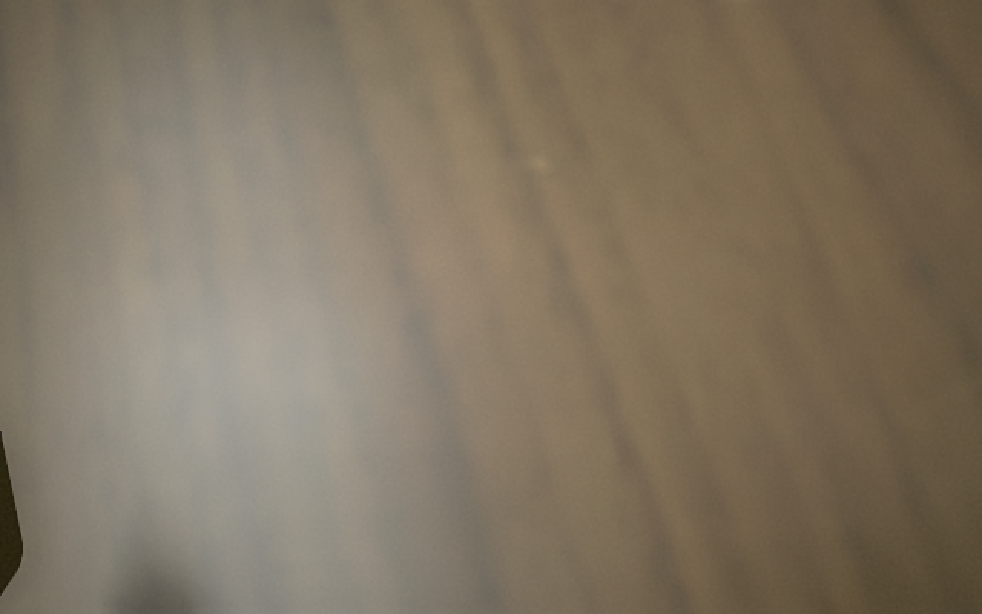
- Estimate how far the spot at pixel column 140, row 507 sits to the left or right of the gripper tips. Give it in metres.
- The off-center distance of the spot at pixel column 140, row 507 from the gripper centerline is 0.03m to the left.
- Robot, how far forward along the tool axis is the spot at pixel column 312, row 232 from your fingertips (metres)?
- The along-axis distance from the fingertips to the spot at pixel column 312, row 232 works out to 0.03m.
- End effector frame, image vertical: up or down toward the spot at pixel column 140, row 507?
- To be aimed dead at the spot at pixel column 140, row 507, I should move in my camera view down.
- The spot at pixel column 140, row 507: still ahead of the fingertips after they advance 0.03m in the direction they face?
- no
- Lateral shift needed to align the end effector with the spot at pixel column 312, row 232 (metres)?
- The side offset from the fingertips to the spot at pixel column 312, row 232 works out to 0.02m to the left.
